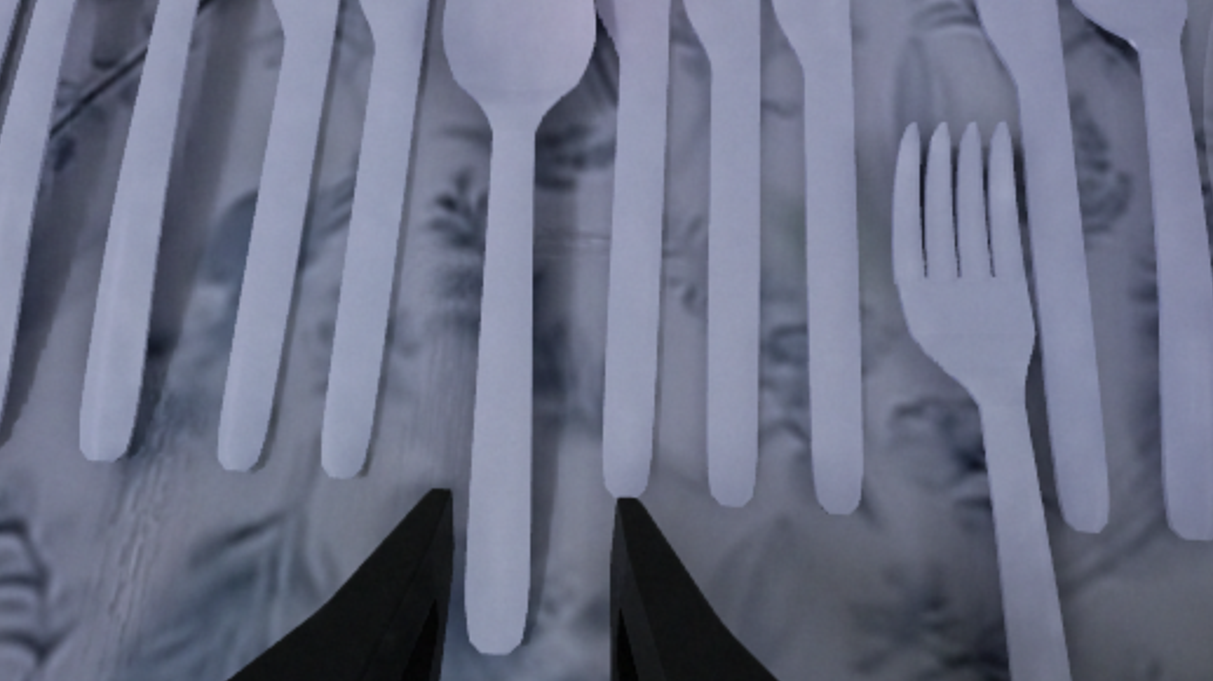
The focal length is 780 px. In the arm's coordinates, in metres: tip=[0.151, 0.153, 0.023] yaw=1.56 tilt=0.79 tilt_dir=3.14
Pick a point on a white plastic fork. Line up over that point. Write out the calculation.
White plastic fork: pixel (995, 315)
Going straight down, the gripper lands at: (537, 526)
Gap right in the image ≈ 0.089 m
Gap up in the image ≈ 0.044 m
Image right, in the arm's axes = (cos(yaw), sin(yaw)) = (cos(1.56), sin(1.56)) = (0.011, 1.000)
Image up, in the arm's axes = (-sin(yaw), cos(yaw)) = (-1.000, 0.011)
Move = gap right · image right + gap up · image up = 0.089 · (0.011, 1.000) + 0.044 · (-1.000, 0.011) = (-0.043, 0.089) m
Goal = tip + move = (0.151, 0.153) + (-0.043, 0.089) = (0.108, 0.242) m
Length of the move = √((-0.043)² + 0.089²) = 0.099 m
Lined up before the move (within 0.02 m)? 0.099 ≥ 0.02, so no
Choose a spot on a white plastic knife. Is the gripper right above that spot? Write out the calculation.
White plastic knife: pixel (735, 301)
Going straight down, the gripper lands at: (537, 526)
Gap right in the image ≈ 0.038 m
Gap up in the image ≈ 0.045 m
Image right, in the arm's axes = (cos(yaw), sin(yaw)) = (cos(1.56), sin(1.56)) = (0.011, 1.000)
Image up, in the arm's axes = (-sin(yaw), cos(yaw)) = (-1.000, 0.011)
Move = gap right · image right + gap up · image up = 0.038 · (0.011, 1.000) + 0.045 · (-1.000, 0.011) = (-0.045, 0.038) m
Goal = tip + move = (0.151, 0.153) + (-0.045, 0.038) = (0.106, 0.191) m
Length of the move = √((-0.045)² + 0.038²) = 0.059 m
Lined up (within 0.02 m)? 0.059 ≥ 0.02, so no
